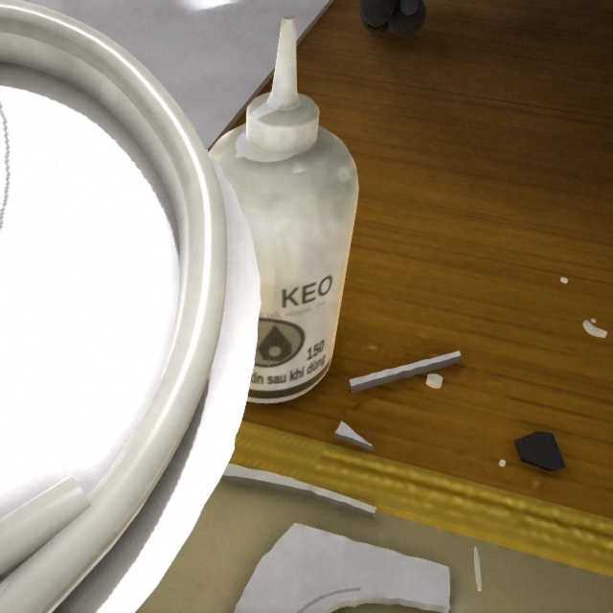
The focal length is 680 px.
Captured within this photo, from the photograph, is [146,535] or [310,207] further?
[310,207]

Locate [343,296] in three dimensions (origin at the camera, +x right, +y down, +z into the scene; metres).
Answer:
(0.017, -0.005, 0.309)

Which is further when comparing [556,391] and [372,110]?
[372,110]

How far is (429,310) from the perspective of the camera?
0.30 metres

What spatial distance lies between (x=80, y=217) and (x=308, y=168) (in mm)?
103

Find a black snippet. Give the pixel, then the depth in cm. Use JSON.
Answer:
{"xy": [540, 443], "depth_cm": 25.1}

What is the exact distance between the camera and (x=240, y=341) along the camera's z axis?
0.11 m

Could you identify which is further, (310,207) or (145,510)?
(310,207)

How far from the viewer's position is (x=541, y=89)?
0.46 metres

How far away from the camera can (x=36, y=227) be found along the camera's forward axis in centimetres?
10.7

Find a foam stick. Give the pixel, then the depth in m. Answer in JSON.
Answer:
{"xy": [354, 385], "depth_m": 0.265}

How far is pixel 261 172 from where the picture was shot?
200 mm

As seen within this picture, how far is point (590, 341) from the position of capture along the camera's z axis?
293 mm

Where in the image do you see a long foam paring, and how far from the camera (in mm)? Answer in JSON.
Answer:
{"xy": [291, 485], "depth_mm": 236}

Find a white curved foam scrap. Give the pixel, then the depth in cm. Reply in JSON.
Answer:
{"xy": [342, 576], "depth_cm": 21.3}

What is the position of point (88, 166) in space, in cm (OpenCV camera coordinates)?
(-3.7, -2.4, 11.6)

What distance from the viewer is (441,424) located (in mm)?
259

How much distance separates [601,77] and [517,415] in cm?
32.2

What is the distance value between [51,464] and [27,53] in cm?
7.3

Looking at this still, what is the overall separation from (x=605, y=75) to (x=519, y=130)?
11.4 cm

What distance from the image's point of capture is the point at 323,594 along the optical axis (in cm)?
20.9
